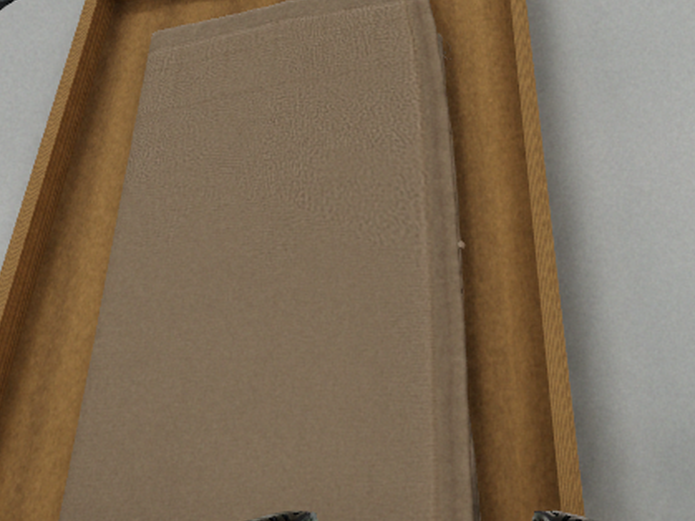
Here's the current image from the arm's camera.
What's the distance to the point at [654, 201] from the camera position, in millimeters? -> 396 mm.
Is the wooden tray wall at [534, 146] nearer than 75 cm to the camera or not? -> Yes.
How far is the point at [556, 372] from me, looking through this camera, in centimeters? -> 33.5 cm.
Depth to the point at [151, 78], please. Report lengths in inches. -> 19.9 in.
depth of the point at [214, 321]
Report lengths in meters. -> 0.397 m.
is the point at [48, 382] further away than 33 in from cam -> No.
